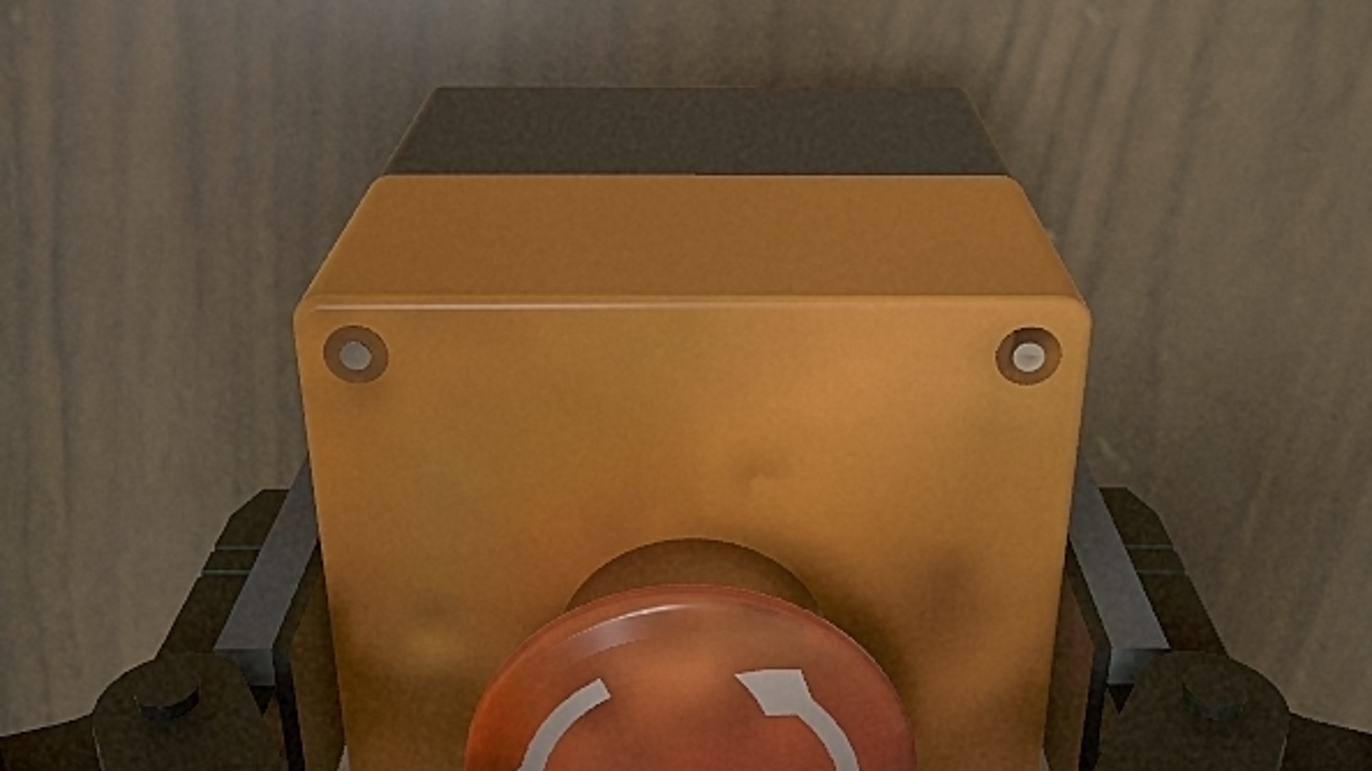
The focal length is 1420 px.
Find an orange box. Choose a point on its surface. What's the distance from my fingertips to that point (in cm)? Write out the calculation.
Where the fingertips would meet: at (694, 507), depth ~ 16.3 cm
Orange box: at (627, 635), depth ~ 11.6 cm
Ahead = object depth - fingertip depth = 11.6 - 16.3 = -4.7 cm
Right of the fingertips ~ -0.5 cm
Down from the fingertips ~ 0.1 cm
Straight-line distance = sqrt(ahead**2 + right**2 + down**2) = sqrt((-4.7)**2 + (-0.5)**2 + 0.1**2) = 4.7 cm
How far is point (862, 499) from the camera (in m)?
0.132
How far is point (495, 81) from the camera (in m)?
0.214
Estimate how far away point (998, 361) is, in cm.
12.6
